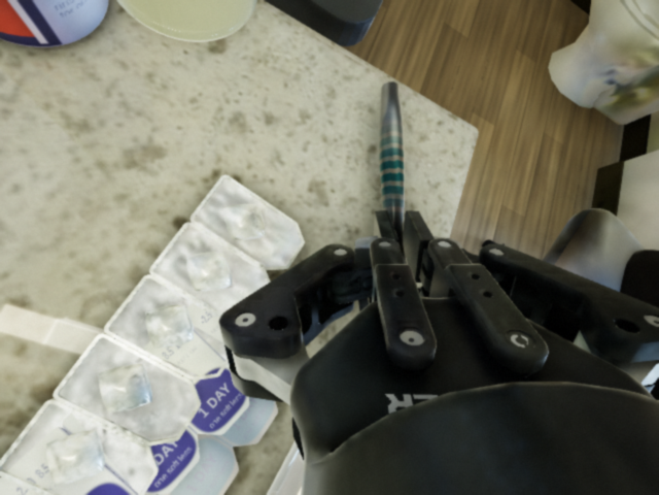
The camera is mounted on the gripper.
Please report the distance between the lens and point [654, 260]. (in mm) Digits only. 816
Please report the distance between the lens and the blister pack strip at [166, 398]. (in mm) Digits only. 140
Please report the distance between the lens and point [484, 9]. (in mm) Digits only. 1454
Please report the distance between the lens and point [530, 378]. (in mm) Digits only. 74
